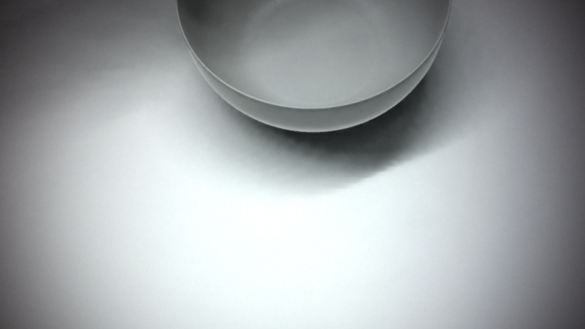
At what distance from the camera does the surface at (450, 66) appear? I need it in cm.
142 centimeters
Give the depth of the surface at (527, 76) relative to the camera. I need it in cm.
141 centimeters
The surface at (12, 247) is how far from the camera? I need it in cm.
136 centimeters
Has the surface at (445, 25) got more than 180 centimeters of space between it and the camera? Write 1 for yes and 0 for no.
0
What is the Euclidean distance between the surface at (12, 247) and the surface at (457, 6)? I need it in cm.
33 centimeters
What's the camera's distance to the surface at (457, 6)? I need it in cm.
144 centimeters
